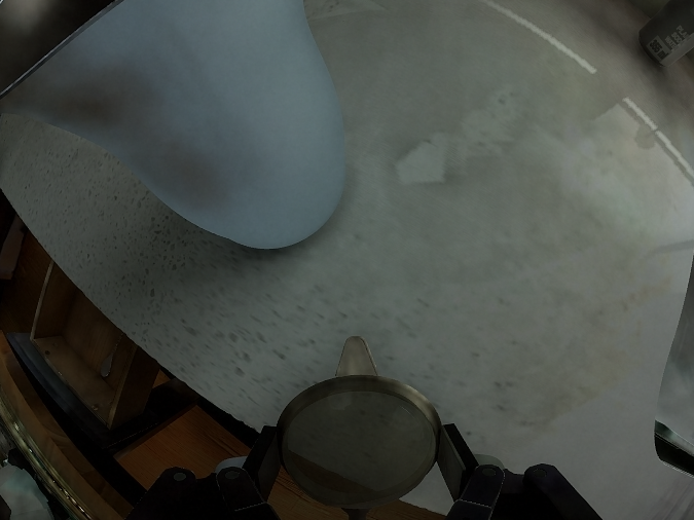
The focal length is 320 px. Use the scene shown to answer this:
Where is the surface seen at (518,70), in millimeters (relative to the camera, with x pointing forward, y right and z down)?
(188, 129, -144)

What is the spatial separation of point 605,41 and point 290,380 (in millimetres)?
414

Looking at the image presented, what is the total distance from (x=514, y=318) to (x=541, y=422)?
78 mm

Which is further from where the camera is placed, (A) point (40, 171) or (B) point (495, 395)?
(A) point (40, 171)

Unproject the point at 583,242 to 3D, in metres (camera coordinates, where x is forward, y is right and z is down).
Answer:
(0.175, 0.160, -0.013)

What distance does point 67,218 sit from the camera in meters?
0.18

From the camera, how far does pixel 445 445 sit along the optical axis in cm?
11.8

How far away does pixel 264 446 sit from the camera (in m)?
0.11

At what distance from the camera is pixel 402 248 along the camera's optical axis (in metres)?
0.18

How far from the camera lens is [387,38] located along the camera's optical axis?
0.625 feet

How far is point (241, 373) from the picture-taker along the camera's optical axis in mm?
171

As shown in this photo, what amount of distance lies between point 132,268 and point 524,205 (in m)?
0.26

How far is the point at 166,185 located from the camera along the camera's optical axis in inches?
3.02

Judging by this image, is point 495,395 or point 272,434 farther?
point 495,395

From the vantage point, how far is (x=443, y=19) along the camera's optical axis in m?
0.19

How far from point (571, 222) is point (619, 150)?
0.10 meters

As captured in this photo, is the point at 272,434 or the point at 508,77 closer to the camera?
the point at 272,434
